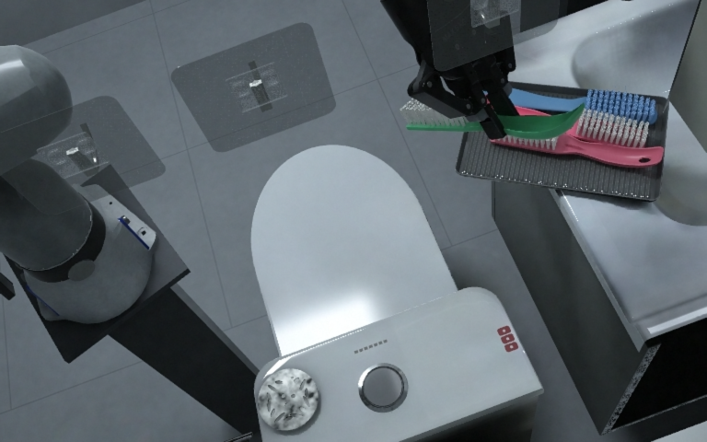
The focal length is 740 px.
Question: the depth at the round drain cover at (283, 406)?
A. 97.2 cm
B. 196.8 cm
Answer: A. 97.2 cm

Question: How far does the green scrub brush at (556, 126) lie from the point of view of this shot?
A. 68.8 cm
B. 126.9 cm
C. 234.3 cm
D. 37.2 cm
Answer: A. 68.8 cm

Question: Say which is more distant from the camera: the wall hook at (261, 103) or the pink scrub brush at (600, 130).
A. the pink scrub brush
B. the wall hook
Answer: A. the pink scrub brush

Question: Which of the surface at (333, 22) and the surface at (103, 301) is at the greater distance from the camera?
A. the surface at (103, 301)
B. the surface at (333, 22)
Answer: B. the surface at (333, 22)

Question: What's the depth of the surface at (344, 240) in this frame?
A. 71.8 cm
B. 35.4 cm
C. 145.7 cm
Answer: C. 145.7 cm

